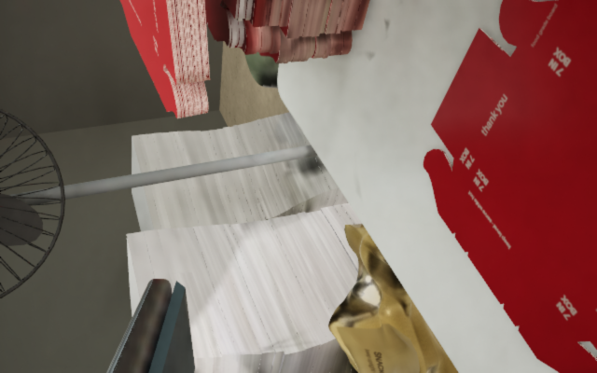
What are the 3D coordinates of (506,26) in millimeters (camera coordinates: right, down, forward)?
(161, -123, 437)

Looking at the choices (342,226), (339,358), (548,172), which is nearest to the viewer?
(548,172)

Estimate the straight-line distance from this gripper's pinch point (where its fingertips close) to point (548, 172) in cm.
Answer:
36.0

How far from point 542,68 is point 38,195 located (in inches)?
48.56

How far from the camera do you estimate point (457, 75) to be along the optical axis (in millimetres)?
500

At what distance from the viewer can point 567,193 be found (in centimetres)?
41.2

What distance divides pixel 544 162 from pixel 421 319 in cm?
41.1

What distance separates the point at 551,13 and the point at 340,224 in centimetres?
92.9

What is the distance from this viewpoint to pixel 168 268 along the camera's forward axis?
1143mm

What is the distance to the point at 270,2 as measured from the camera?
57.7 centimetres

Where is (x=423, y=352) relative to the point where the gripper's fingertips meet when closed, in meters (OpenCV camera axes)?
(0.156, 0.209, 0.695)

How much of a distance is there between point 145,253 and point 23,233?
295 mm

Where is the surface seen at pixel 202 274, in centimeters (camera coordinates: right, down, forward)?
(-19.5, 18.0, 115.6)

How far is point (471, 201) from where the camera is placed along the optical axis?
0.514 m

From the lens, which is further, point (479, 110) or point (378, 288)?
point (378, 288)

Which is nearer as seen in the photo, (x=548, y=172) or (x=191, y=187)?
(x=548, y=172)

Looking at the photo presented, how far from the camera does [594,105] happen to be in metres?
0.378

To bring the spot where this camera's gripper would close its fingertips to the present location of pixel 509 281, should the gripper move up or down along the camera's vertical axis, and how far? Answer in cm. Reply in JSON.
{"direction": "down", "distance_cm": 5.4}

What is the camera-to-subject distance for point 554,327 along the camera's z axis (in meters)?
0.448

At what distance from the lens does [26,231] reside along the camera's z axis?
1236mm

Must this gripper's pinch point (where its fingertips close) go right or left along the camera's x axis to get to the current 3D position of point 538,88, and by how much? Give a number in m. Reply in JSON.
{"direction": "right", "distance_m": 0.158}

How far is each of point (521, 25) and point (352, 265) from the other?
84.8cm

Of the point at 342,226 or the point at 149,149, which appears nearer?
the point at 342,226

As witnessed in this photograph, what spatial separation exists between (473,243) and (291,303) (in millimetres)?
660

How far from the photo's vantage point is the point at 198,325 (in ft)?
3.431

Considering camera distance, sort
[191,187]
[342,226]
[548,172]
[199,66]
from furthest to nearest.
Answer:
[191,187], [342,226], [199,66], [548,172]

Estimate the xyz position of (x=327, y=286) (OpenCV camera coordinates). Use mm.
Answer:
(61, 207, 1170)
